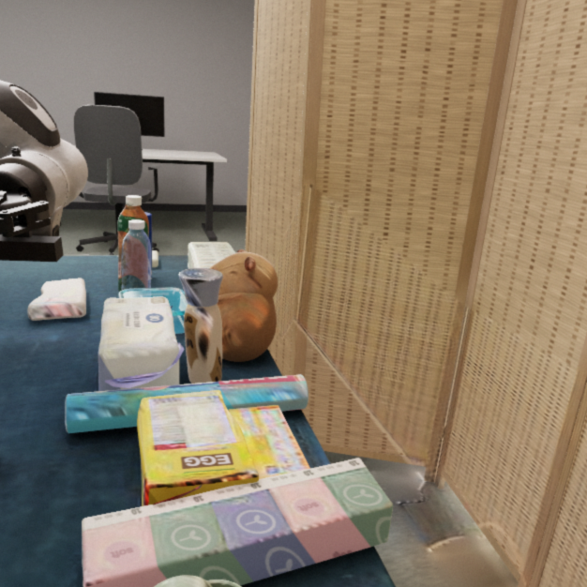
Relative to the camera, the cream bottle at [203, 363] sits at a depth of 0.731 m.
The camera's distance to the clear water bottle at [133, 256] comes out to 1.022 m.
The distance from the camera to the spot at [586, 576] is 1.055 m.
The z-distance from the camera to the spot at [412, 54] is 1.403 m.
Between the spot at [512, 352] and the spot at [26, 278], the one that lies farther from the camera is the spot at [512, 352].
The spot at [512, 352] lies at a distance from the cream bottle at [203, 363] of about 0.931 m.
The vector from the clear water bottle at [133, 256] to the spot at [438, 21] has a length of 0.993 m.
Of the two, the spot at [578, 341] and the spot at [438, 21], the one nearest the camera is the spot at [578, 341].
